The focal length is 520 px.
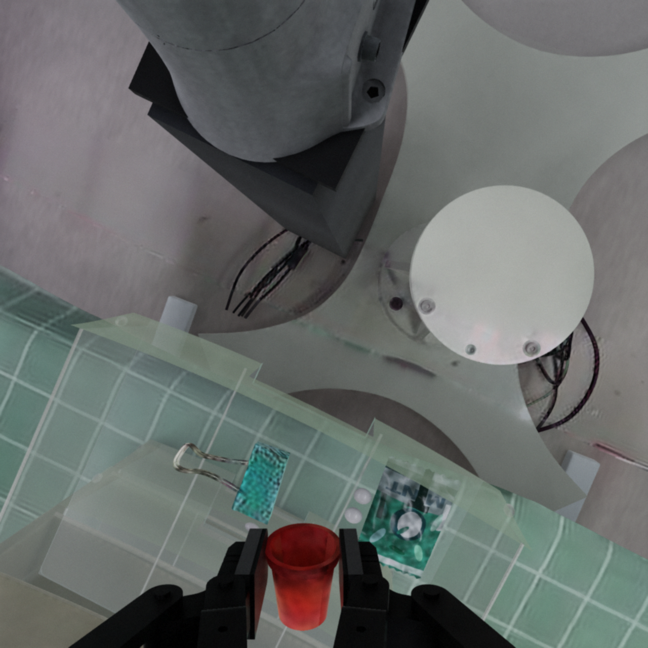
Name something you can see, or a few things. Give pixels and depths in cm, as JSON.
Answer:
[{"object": "red cup", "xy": [303, 548], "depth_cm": 21.7}, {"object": "teal binder clip", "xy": [257, 504], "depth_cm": 25.7}]

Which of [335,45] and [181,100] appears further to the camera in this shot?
[181,100]

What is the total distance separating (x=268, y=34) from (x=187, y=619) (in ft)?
0.784

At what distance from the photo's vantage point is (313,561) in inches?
8.52

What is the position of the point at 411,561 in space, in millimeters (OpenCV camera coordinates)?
(43, 117, 256)

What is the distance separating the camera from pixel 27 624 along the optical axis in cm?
20.0

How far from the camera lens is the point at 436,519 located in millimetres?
252

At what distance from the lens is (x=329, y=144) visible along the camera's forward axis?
1.229 ft

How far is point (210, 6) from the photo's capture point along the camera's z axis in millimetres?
208

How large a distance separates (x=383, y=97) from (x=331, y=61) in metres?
0.085

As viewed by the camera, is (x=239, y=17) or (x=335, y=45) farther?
(x=335, y=45)

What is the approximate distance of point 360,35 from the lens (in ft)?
1.058

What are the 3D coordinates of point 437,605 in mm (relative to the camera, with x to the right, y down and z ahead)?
(33, 82, 152)

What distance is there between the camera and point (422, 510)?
0.823ft

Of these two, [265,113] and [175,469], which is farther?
[265,113]

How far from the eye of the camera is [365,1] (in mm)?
303

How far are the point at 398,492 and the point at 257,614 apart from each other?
0.318 ft
